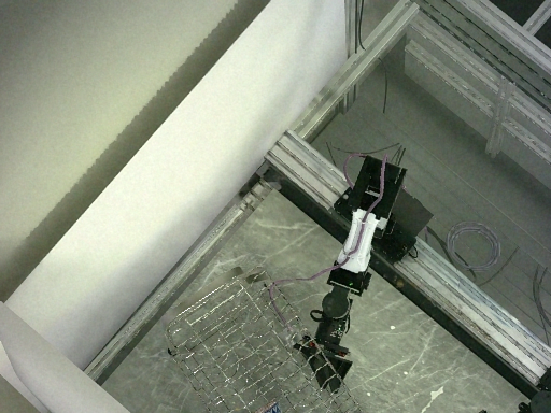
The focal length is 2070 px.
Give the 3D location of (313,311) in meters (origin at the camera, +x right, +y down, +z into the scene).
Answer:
(0.081, 0.223, 4.391)

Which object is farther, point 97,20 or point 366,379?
point 366,379

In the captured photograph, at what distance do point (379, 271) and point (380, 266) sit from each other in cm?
1.3

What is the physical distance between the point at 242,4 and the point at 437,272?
37.99 inches

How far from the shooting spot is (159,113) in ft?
13.303

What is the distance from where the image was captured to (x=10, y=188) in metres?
3.572

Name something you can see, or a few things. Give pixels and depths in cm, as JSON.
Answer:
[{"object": "silver metal dish rack", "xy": [231, 273], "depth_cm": 427.5}]

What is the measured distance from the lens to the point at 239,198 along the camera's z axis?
4.791 m

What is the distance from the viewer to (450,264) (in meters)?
4.689

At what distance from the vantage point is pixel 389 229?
4574mm

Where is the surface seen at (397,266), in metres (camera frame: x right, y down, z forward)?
(0.277, 0.135, 4.691)

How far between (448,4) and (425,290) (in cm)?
68.7

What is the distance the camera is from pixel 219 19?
12.941 ft

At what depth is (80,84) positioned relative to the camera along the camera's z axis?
11.467 ft

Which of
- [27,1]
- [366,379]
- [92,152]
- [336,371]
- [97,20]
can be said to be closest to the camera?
[27,1]

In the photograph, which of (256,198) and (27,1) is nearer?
(27,1)

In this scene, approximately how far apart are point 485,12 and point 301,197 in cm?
102.7

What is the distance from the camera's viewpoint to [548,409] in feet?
13.115
